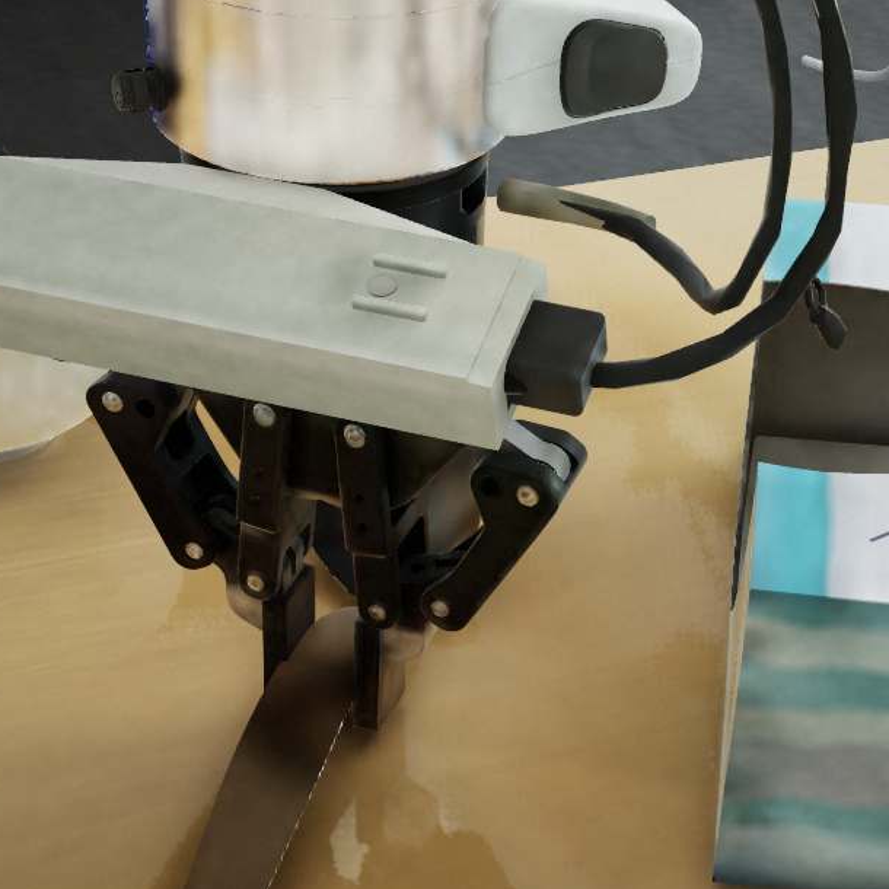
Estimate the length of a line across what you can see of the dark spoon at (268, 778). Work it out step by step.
Real size ≈ 2.4 cm
Endpoints: (230, 761), (310, 797)
Apparent size = √((310 − 230)² + (797 − 761)²) = 88 px
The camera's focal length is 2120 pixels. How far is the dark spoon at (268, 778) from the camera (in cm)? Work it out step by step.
Depth = focal length × real size ÷ apparent size = 2120 × 2.4 ÷ 88 = 57.8 cm
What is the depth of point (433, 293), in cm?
43.4
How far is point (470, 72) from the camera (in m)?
0.48
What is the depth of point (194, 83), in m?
0.47
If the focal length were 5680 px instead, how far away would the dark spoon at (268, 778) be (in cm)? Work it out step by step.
Depth = focal length × real size ÷ apparent size = 5680 × 2.4 ÷ 88 = 154.9 cm
